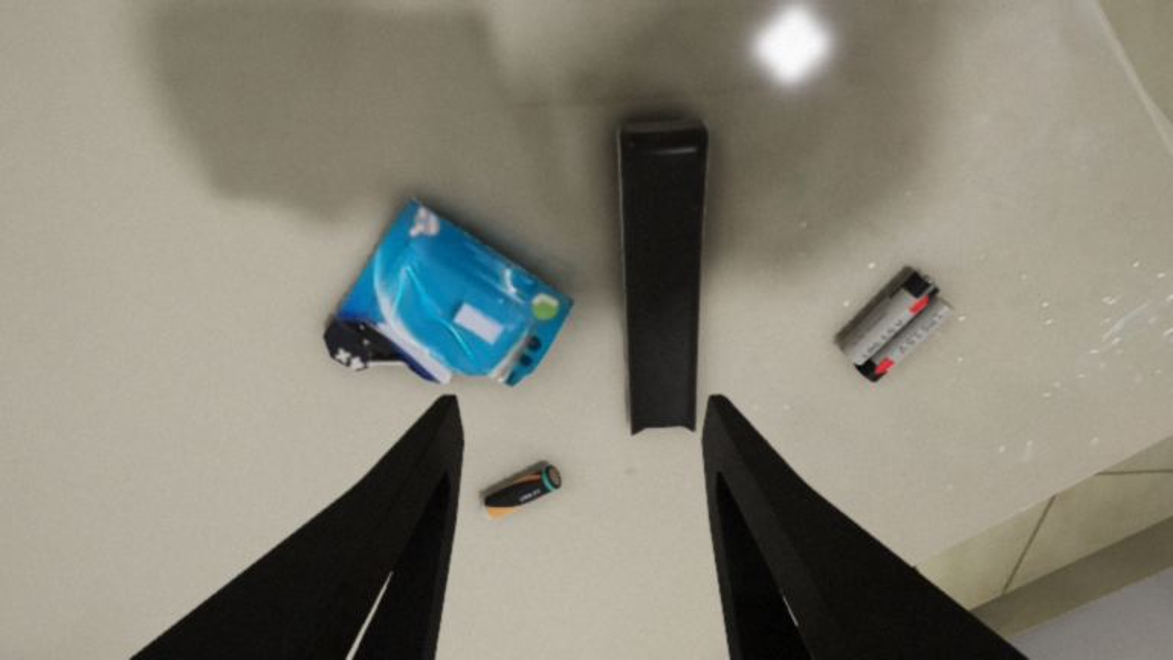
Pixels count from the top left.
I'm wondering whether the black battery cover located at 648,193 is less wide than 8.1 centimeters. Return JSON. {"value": true}
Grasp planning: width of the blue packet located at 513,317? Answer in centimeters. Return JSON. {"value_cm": 8.8}
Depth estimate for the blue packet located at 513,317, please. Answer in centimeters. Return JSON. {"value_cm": 27.5}
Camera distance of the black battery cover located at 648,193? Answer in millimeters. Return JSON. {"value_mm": 243}
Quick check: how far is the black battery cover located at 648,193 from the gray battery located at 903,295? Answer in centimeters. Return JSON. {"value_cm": 12.9}
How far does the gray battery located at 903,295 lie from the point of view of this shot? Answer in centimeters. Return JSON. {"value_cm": 27.6}
